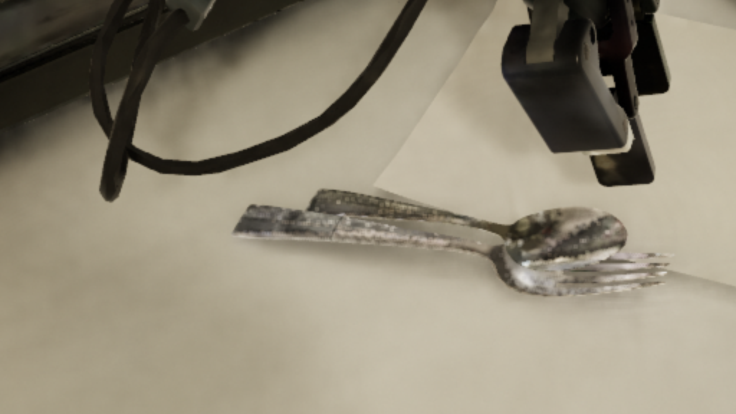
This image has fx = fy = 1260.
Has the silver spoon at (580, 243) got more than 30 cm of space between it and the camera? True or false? True.
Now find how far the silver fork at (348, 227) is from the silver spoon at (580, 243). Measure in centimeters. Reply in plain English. The straight-line distance between the silver spoon at (580, 243) and the silver fork at (348, 227) is 10.7 cm.
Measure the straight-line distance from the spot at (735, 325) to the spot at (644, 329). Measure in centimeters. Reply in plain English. A straight line from the spot at (735, 325) to the spot at (644, 329) would be 3.6 cm long.
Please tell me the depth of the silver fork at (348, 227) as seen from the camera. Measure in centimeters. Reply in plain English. The silver fork at (348, 227) sits 57.5 cm from the camera.
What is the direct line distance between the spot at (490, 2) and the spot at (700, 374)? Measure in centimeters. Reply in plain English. A straight line from the spot at (490, 2) to the spot at (700, 374) would be 26.0 cm long.
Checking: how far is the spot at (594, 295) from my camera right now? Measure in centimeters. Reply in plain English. In camera coordinates, the spot at (594, 295) has a depth of 52.8 cm.
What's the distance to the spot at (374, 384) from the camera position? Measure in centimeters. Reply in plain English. The estimated depth of the spot at (374, 384) from the camera is 52.6 cm.
